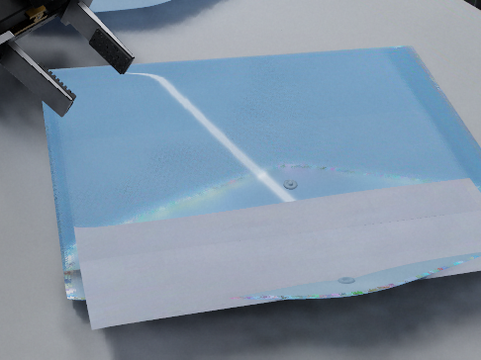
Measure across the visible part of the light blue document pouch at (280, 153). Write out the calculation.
Physical size ≈ 33.9 cm
Endpoints: (52, 186), (467, 127)
Size in the image = √((467 − 52)² + (186 − 127)²) = 419 px
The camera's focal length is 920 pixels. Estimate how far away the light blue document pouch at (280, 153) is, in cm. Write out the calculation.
Distance = focal length × physical size ÷ size in the image = 920 × 33.9 ÷ 419 = 74.4 cm
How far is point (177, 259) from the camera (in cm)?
61.0
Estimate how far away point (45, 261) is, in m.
0.609
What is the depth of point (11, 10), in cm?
70.9
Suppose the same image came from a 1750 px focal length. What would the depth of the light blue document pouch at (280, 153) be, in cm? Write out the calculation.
Distance = focal length × physical size ÷ size in the image = 1750 × 33.9 ÷ 419 = 141.6 cm
